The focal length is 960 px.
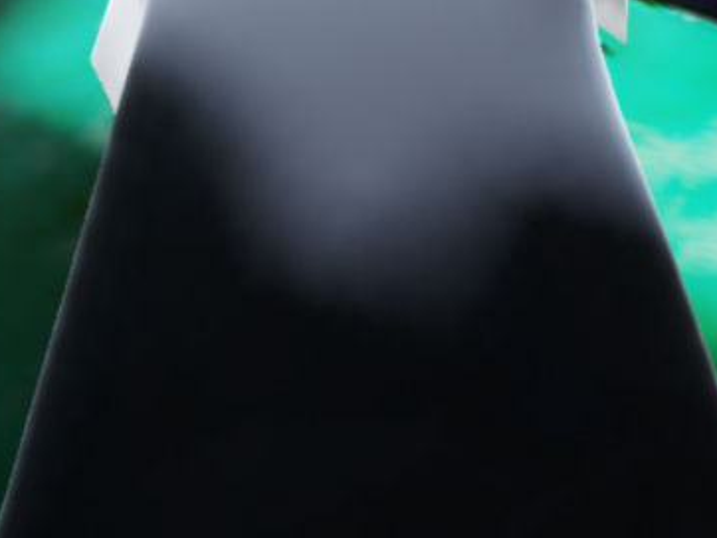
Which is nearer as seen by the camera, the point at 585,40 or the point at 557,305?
the point at 557,305

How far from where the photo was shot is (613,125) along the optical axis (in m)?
0.187

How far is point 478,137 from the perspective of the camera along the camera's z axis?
0.185 metres

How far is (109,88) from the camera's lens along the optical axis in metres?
0.266

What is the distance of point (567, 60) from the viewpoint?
20.0 cm

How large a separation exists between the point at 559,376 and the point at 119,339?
0.074 metres

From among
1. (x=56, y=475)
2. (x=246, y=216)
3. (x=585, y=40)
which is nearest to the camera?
(x=56, y=475)

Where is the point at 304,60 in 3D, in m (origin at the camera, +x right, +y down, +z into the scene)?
(-0.012, -0.047, 0.213)

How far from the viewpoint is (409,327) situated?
15.6cm

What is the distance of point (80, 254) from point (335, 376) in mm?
65

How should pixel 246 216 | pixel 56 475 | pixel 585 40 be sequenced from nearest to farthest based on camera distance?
pixel 56 475 < pixel 246 216 < pixel 585 40

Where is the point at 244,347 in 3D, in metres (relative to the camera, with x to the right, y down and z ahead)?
(-0.019, 0.013, 0.159)

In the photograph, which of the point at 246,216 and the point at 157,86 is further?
the point at 157,86

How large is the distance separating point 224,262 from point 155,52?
0.261 feet

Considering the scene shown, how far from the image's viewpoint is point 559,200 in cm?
17.1

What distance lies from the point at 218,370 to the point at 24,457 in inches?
1.33

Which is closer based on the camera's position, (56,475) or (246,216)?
(56,475)

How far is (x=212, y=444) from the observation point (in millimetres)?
148

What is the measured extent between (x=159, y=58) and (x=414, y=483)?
5.19 inches

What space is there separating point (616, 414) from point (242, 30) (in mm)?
133

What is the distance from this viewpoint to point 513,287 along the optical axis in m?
0.159

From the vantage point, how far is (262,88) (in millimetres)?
208

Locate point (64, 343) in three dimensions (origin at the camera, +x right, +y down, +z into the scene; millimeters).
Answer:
(-52, 13, 171)
